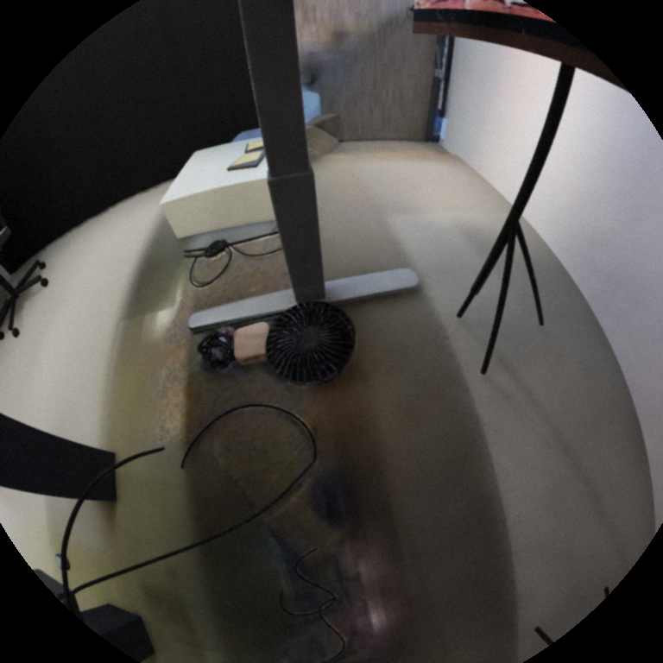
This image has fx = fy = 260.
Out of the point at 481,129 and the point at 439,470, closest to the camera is the point at 439,470.
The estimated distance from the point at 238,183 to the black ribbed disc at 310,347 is 64.3 centimetres.
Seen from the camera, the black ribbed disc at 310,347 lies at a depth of 55.5 centimetres.
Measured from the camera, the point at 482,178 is 112.5 centimetres away.
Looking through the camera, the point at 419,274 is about 76.2 centimetres away.
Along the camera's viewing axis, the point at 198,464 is 50.8 centimetres out.
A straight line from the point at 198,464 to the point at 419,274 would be 79.8 centimetres long.
